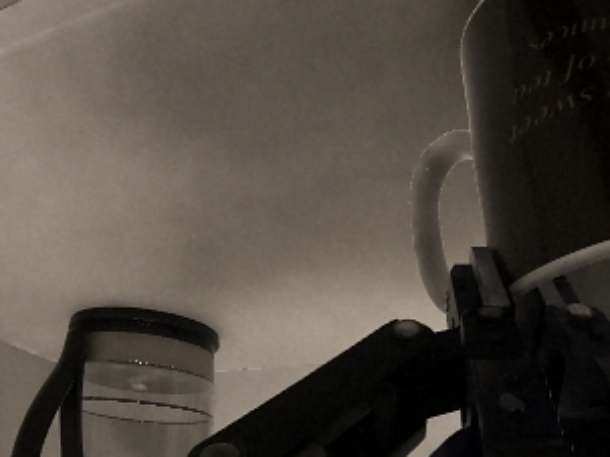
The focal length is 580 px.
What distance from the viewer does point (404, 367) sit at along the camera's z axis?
4.04 inches

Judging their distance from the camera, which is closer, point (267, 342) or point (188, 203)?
point (188, 203)

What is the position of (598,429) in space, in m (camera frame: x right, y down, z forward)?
(0.045, 0.033, 0.079)

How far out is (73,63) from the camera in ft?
0.774

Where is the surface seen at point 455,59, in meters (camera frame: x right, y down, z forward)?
(0.063, -0.071, 0.230)

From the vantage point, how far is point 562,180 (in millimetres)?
125

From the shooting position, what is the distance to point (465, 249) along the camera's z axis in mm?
405

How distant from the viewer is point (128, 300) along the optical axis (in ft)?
1.686

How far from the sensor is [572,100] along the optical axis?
0.425 ft

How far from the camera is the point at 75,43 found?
8.85 inches

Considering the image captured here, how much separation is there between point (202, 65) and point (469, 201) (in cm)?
18.5

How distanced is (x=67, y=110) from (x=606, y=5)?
23.9 centimetres

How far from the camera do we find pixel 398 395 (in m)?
0.114

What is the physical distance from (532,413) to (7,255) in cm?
44.8

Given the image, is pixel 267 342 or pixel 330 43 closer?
pixel 330 43

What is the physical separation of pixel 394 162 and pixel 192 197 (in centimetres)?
12.2
